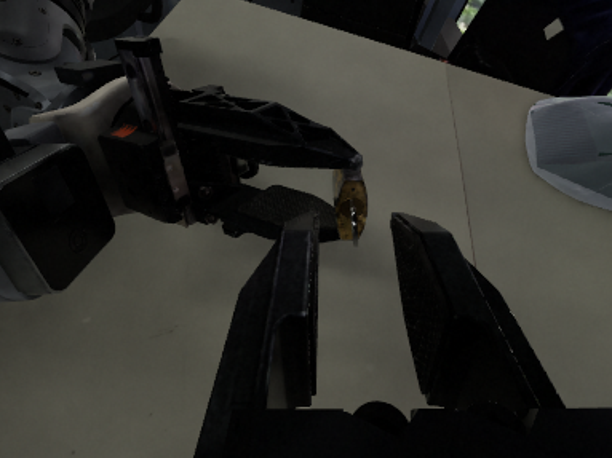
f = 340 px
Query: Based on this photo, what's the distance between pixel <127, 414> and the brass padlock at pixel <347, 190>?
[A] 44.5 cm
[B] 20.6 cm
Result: [B]
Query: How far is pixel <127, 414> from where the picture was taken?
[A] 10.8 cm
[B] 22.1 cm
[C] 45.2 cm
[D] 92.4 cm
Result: [B]
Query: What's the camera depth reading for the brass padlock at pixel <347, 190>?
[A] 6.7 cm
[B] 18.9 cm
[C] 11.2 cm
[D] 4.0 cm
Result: [C]
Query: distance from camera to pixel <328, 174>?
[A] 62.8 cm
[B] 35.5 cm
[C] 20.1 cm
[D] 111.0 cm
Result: [B]
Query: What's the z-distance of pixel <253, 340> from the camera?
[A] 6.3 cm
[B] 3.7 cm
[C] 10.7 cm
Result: [A]
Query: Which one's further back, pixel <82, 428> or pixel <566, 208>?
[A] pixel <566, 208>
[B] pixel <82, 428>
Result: [A]
